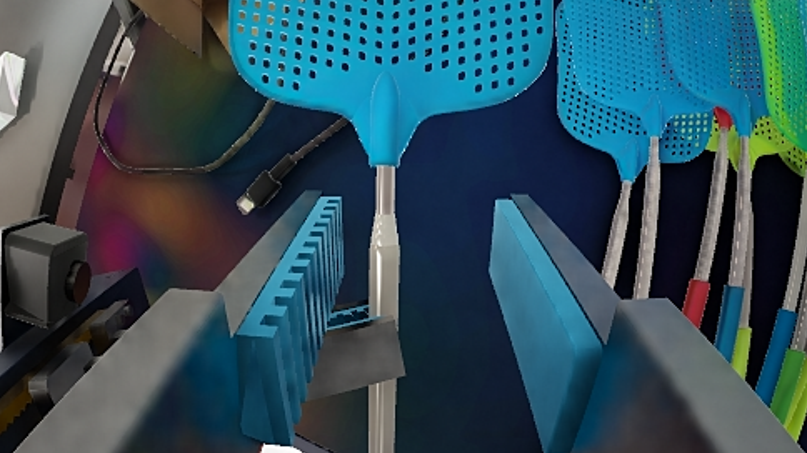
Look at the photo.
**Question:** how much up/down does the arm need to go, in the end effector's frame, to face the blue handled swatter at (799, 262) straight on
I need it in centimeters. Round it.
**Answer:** 5 down

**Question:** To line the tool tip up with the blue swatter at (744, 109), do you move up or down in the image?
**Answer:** up

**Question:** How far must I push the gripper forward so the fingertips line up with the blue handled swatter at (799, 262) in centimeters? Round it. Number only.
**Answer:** 8

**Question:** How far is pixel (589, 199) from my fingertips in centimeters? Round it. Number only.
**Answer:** 18

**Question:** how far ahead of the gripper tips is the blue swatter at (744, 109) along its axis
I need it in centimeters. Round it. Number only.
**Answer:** 12

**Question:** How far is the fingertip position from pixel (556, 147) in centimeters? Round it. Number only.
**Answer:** 18

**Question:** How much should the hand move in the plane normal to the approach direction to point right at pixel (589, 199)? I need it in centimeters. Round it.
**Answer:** 10 right; 4 down

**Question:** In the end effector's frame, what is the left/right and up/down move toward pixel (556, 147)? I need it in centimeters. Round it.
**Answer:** 8 right; 1 down

